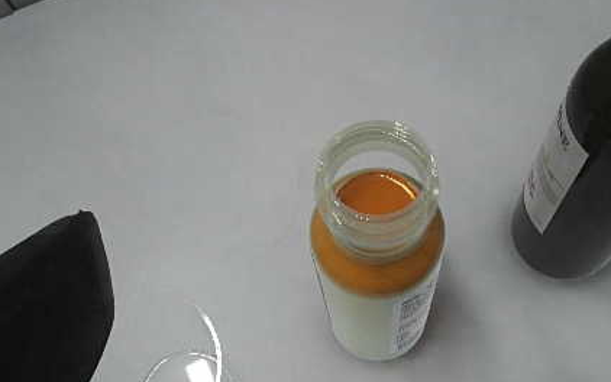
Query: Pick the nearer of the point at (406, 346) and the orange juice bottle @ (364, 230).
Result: orange juice bottle @ (364, 230)
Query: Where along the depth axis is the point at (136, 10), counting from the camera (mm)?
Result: 486
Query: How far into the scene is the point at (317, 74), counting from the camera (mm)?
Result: 452
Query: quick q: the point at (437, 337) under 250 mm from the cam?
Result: No
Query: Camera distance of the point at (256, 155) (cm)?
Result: 43.2
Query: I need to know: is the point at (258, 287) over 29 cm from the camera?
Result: Yes
